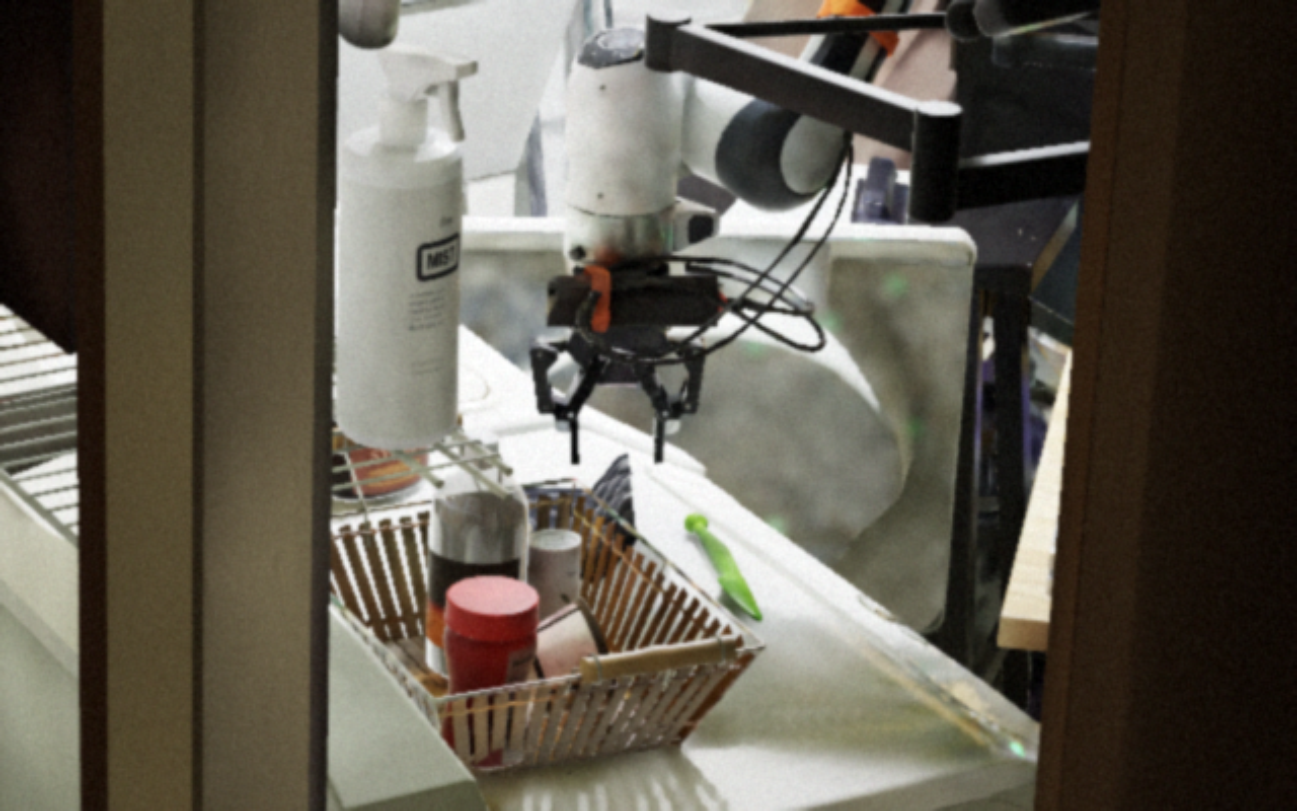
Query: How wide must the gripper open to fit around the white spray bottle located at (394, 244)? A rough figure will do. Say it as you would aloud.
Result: eight centimetres
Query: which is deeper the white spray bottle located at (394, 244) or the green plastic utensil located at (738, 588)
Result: the green plastic utensil
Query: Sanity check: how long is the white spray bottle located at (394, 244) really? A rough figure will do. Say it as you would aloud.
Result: twenty-seven centimetres
